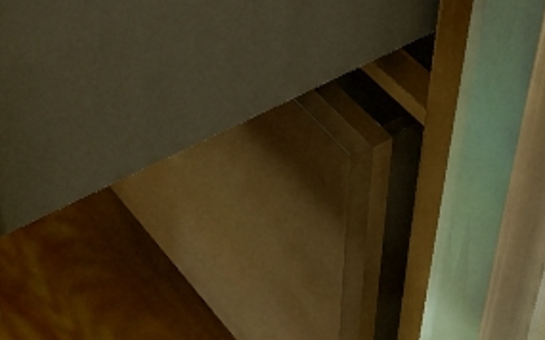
* **the spot at (276, 159)-the spot at (190, 4) closer to camera:** the spot at (190, 4)
* **excess range of the spot at (144, 323) relative to the spot at (35, 115):** 23.5 inches
* **the spot at (412, 289) z-depth:** 28.5 inches
* **the spot at (371, 37) distance from viewpoint:** 24.3 inches
* **the spot at (35, 237) depth (from camera):** 46.6 inches
* **dist the spot at (276, 159) to the spot at (35, 237):** 20.3 inches
